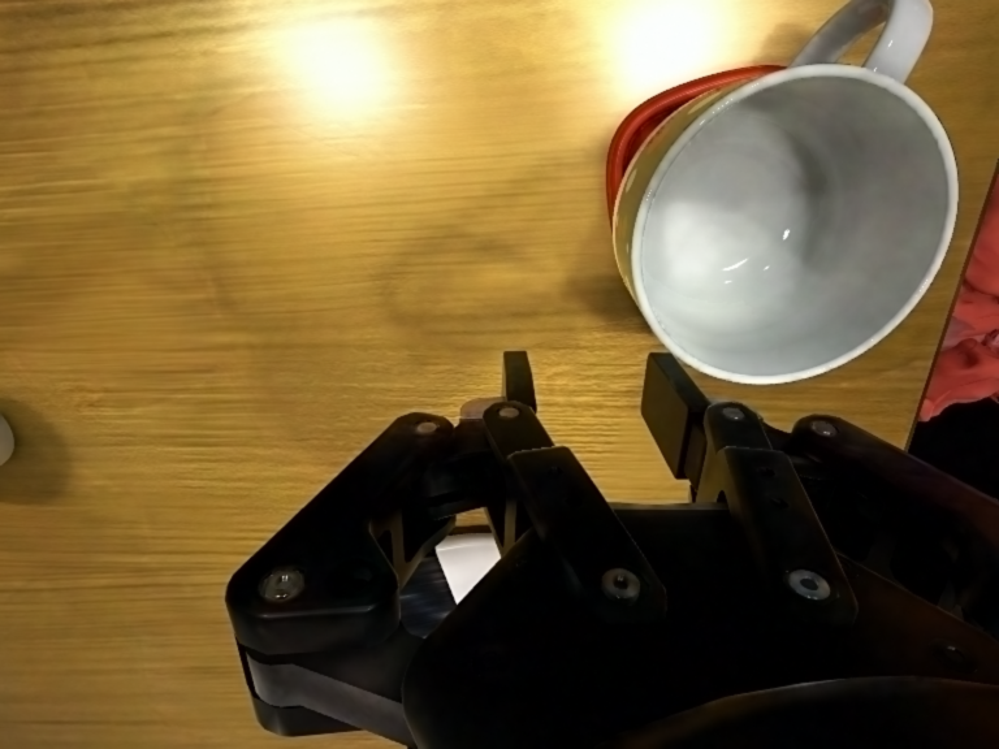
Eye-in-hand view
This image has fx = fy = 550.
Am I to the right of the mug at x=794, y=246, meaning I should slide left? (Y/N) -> N
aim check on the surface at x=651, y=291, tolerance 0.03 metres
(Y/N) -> N
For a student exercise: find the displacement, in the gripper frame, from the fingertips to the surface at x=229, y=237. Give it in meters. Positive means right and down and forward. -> [-0.174, -0.011, 0.161]
